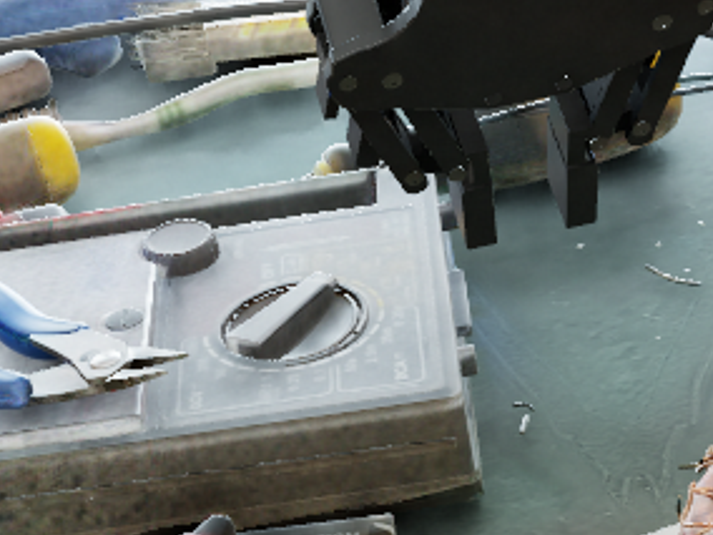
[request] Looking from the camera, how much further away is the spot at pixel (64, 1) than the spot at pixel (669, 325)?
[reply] Approximately 21.8 cm
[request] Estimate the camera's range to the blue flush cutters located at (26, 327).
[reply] Approximately 57.8 cm
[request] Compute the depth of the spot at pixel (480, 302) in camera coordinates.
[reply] Approximately 65.4 cm
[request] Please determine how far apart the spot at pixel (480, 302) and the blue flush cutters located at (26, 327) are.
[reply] Approximately 14.0 cm
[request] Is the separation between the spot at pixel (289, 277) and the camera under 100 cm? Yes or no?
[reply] Yes
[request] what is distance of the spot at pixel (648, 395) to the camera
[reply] Approximately 59.8 cm
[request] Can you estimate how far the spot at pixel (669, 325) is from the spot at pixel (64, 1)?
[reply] Approximately 31.1 cm
